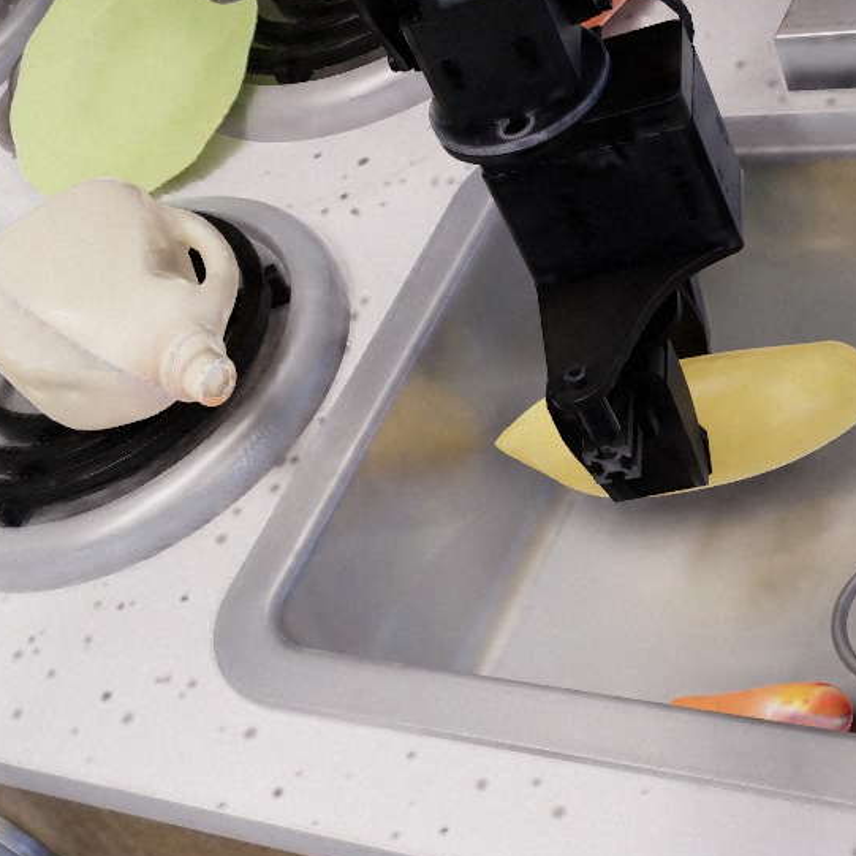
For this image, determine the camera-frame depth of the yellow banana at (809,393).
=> 47.5cm.
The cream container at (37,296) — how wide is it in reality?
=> 6.5cm.
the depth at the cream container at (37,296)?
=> 50.8cm.
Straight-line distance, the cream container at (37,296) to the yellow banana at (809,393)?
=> 18.9cm.
